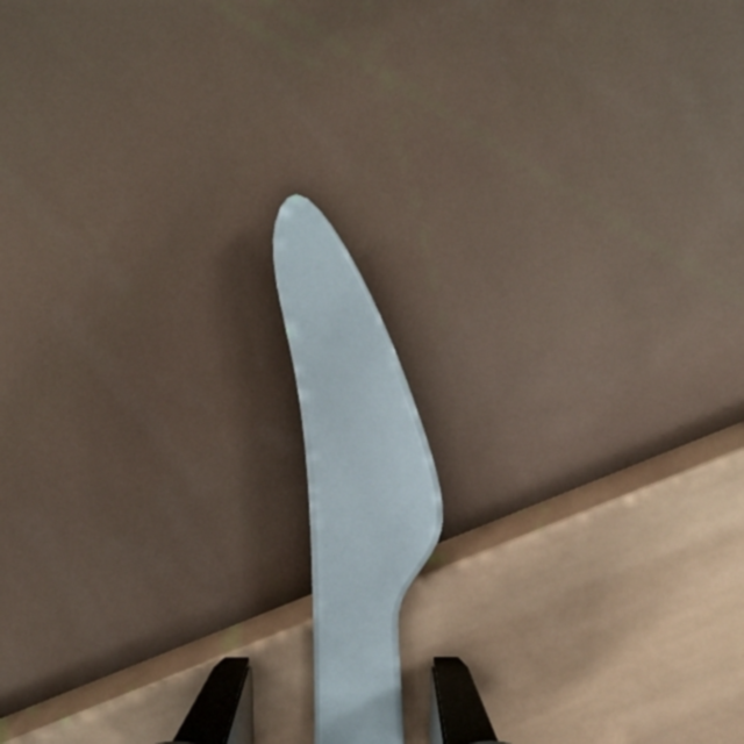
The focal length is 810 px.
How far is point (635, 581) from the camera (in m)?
0.169
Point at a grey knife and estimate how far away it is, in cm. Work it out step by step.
Pixel: (377, 565)
Edges: (307, 472), (433, 462)
Size in the image = √((433 - 307)² + (472 - 462)²) = 126 px
Actual size ≈ 2.6 cm
Distance = focal length × actual size / size in the image = 810 × 2.6 / 126 = 16.7 cm
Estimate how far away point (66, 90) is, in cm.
16.9
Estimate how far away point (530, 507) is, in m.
0.181
